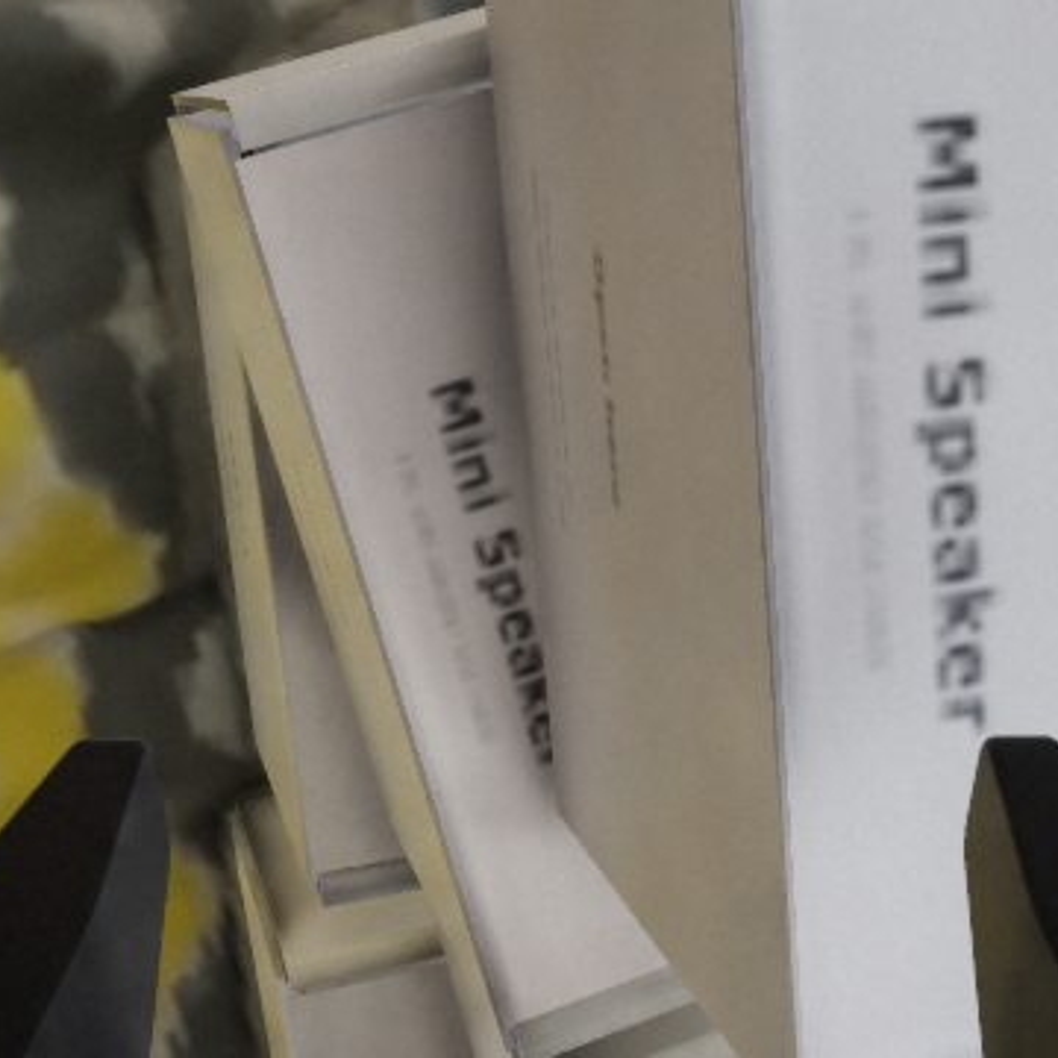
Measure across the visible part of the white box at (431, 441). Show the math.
True size ~ 13.1 cm
Endpoints: (322, 53), (599, 1037)
Size in pixels = sqrt((599 - 322)**2 + (1037 - 53)**2) = 1022 px
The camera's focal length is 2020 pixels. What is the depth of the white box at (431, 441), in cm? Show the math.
Distance = focal length * true size / size in pixels = 2020 * 13.1 / 1022 = 25.9 cm
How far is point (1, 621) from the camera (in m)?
0.397
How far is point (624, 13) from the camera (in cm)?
18.2
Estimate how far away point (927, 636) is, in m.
0.171
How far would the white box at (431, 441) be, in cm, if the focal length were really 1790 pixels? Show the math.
Distance = focal length * true size / size in pixels = 1790 * 13.1 / 1022 = 22.9 cm
